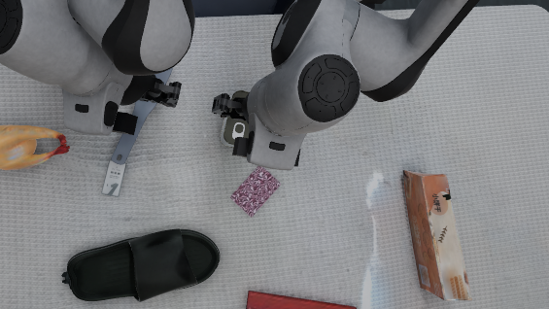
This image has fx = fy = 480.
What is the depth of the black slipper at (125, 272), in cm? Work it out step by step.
True size ≈ 26.6 cm
Edges: (70, 288), (217, 246)
Size in pixels = √((217 − 70)² + (288 − 246)²) = 153 px
Depth = focal length × true size / size in pixels = 480 × 26.6 / 153 = 83.5 cm
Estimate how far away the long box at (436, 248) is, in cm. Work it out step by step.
True size ≈ 23.6 cm
Edges: (422, 173), (447, 300)
Size in pixels = √((447 − 422)² + (300 − 173)²) = 129 px
Depth = focal length × true size / size in pixels = 480 × 23.6 / 129 = 87.8 cm
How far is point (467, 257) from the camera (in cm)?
98.1
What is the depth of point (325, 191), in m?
0.951
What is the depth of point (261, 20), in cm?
96.9
